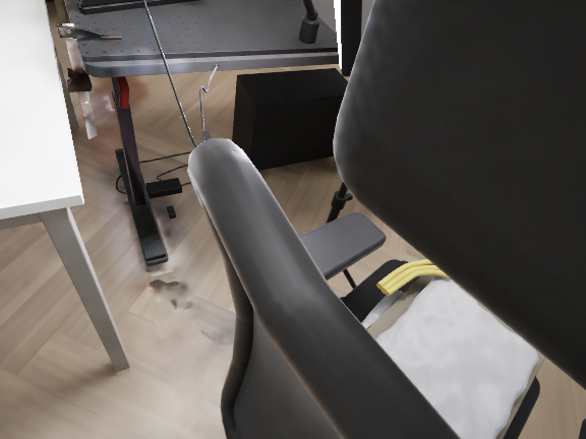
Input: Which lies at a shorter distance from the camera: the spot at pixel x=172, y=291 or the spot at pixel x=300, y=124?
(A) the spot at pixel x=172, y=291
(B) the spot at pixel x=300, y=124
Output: (A)
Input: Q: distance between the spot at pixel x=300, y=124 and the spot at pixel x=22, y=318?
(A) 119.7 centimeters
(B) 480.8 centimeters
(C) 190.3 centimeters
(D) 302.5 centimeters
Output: (A)
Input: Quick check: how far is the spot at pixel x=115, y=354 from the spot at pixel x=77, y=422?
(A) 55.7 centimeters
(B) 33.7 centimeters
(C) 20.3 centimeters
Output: (C)
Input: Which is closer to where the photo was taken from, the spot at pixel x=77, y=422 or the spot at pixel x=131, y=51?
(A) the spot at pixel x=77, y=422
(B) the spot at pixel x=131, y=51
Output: (B)
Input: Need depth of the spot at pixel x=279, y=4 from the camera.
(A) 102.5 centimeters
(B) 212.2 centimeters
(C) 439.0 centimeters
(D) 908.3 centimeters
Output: (A)
